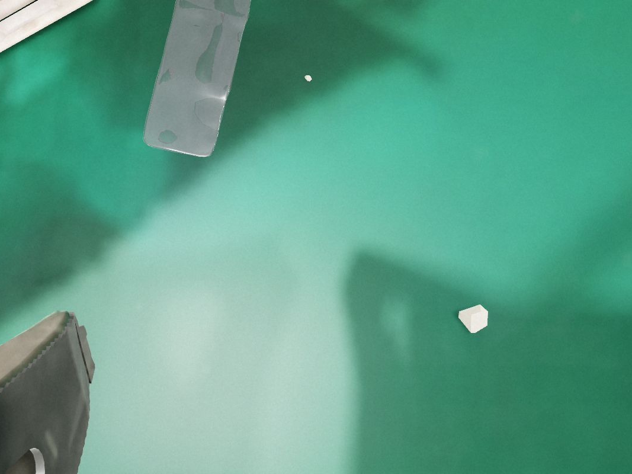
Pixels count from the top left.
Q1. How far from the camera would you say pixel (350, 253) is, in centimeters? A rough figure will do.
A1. Approximately 19 centimeters.

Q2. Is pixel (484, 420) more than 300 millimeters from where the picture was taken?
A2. no

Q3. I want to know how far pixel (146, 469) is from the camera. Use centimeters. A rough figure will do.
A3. Roughly 19 centimeters.

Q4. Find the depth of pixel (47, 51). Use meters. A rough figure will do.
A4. Approximately 0.20 meters.

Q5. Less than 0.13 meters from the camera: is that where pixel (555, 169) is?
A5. no

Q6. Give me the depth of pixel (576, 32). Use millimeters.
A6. Around 180 millimeters.

